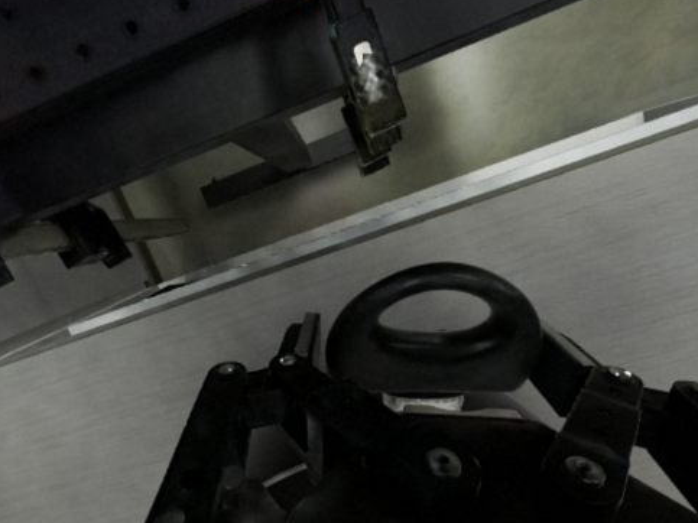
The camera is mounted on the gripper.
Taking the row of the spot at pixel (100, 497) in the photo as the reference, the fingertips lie above it.
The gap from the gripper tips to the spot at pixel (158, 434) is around 9 inches.
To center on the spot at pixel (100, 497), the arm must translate left.
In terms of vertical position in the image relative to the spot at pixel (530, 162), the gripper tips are further down.
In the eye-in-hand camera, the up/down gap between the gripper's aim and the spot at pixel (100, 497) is 7 inches down.
